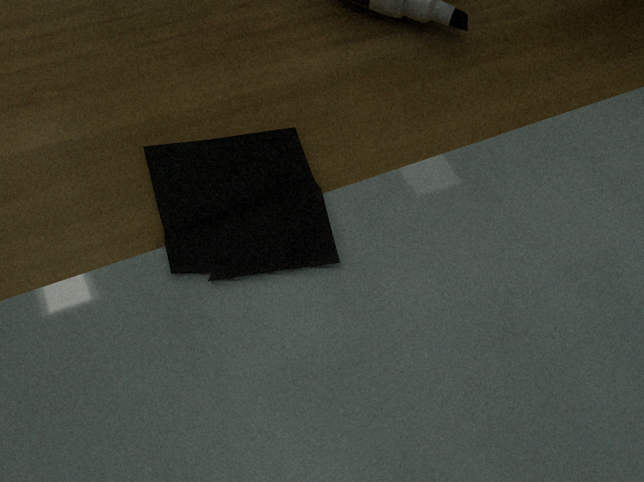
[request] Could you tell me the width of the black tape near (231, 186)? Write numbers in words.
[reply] Forty-nine millimetres
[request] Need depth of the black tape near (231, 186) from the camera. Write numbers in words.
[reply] Two hundred forty-eight millimetres
